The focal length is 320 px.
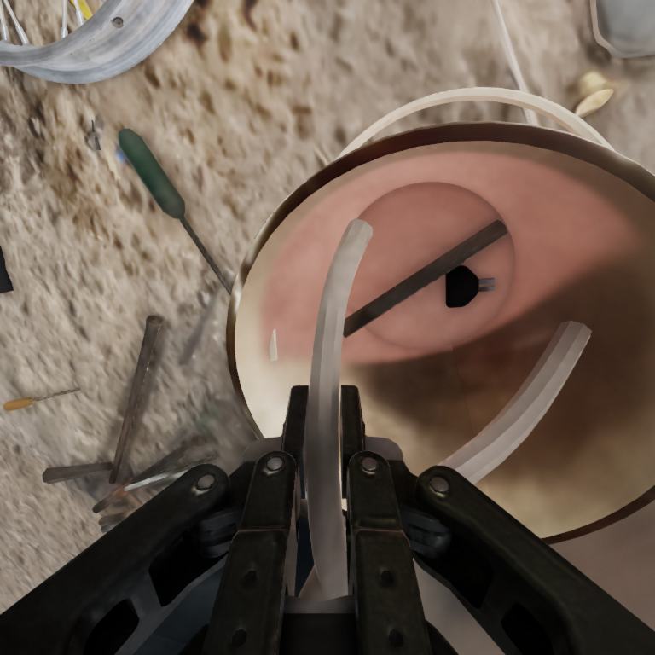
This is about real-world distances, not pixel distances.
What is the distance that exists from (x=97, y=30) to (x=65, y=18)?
0.077 m

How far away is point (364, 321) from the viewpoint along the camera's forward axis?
29.1cm

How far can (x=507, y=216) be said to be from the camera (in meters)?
0.261

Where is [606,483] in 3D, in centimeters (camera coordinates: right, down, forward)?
(13.3, 7.4, 15.2)

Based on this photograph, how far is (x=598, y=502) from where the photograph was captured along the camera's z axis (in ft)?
0.496

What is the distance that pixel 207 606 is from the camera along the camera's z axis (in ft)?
1.195

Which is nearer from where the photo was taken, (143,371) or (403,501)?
(403,501)

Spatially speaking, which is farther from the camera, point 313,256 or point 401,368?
point 401,368

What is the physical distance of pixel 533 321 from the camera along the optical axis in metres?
0.249

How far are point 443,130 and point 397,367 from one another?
236 mm

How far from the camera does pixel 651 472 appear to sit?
0.137 m

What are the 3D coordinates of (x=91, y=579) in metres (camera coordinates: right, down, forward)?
(-0.047, 0.050, 0.064)

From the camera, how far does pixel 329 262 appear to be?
0.297 metres

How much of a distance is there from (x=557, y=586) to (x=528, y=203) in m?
0.199

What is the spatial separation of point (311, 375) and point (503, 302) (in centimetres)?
24.7

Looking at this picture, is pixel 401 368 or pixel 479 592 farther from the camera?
pixel 401 368

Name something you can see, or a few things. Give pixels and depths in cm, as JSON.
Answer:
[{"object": "dark metal rod", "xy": [130, 410], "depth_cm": 50.3}, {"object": "black rounded block", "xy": [460, 293], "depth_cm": 30.2}, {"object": "silver spoked motorcycle wheel", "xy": [123, 43], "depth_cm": 29.5}, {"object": "green handled screwdriver", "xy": [153, 182], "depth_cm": 33.5}, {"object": "flat dark metal bar", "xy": [60, 475], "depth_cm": 63.1}]

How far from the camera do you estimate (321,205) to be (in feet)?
0.525
